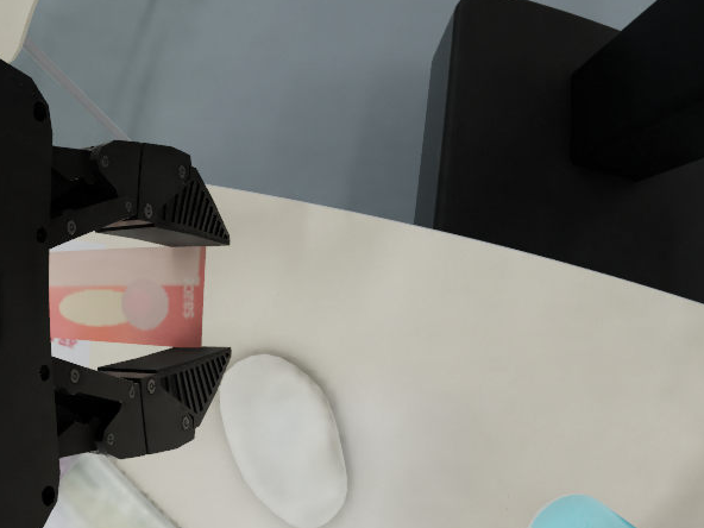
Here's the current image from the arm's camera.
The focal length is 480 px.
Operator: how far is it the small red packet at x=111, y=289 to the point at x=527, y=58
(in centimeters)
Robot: 76.0 cm
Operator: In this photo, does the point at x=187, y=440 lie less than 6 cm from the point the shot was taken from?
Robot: no
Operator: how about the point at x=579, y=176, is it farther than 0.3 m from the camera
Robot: yes
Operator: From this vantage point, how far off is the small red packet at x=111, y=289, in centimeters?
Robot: 19.3 cm
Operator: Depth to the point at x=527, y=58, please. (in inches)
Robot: 28.7 in
